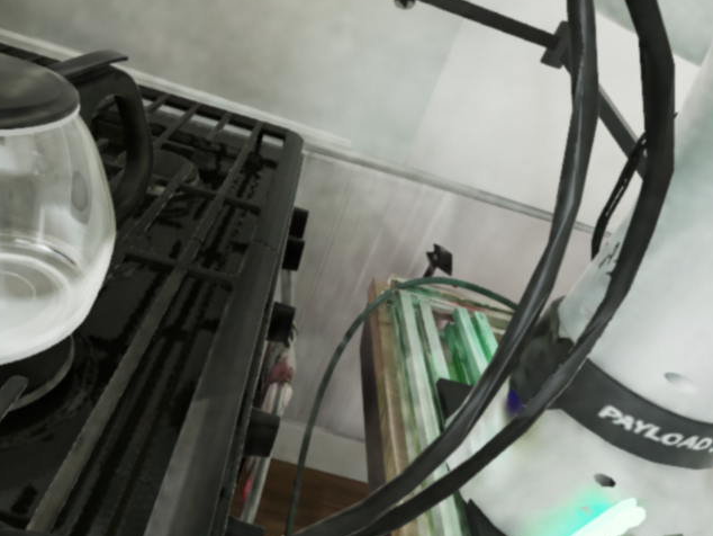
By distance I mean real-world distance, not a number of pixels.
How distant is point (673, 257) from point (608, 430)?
0.343 ft

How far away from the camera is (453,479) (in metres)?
0.15

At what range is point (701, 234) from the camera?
0.798ft

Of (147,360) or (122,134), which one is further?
(122,134)

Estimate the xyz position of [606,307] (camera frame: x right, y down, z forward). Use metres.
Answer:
(0.076, 0.013, 0.157)

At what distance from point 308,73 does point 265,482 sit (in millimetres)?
1039

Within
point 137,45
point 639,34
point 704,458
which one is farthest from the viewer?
point 137,45

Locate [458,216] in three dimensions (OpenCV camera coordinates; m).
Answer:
(0.187, -0.097, 0.945)

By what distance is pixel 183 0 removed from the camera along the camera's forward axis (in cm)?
73.6

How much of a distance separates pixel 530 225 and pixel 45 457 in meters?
0.89

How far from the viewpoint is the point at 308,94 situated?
0.82 metres

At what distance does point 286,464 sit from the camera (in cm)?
131.8

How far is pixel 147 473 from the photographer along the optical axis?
0.840 feet

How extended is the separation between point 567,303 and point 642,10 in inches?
9.37

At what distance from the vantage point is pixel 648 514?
0.31 metres

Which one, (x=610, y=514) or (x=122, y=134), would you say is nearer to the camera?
(x=610, y=514)

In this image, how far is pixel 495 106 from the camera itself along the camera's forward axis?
841 mm
